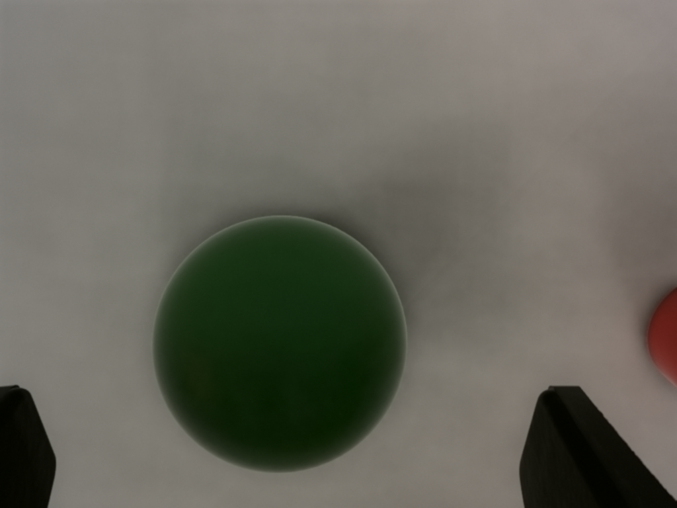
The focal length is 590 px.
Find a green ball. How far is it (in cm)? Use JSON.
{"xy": [262, 343], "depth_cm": 8.5}
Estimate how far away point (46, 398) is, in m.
0.136
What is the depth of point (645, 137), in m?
0.119
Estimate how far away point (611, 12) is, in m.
0.113
